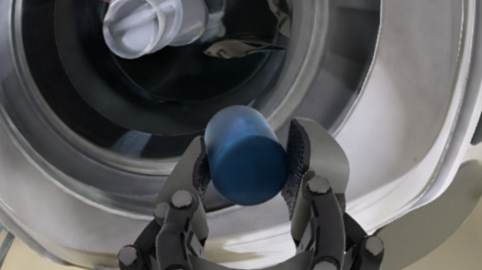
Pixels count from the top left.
I need to line up with the beige printed cloth at x=277, y=1. How far sideways in metres? No need to be exact. Return JSON. Use signs: + is right. Answer: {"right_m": 0.05}
How far forward, along the gripper's axis, is the beige printed cloth at x=277, y=1 from the tips of the jaws in metres? No need to be exact. Return JSON. Answer: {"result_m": 0.25}
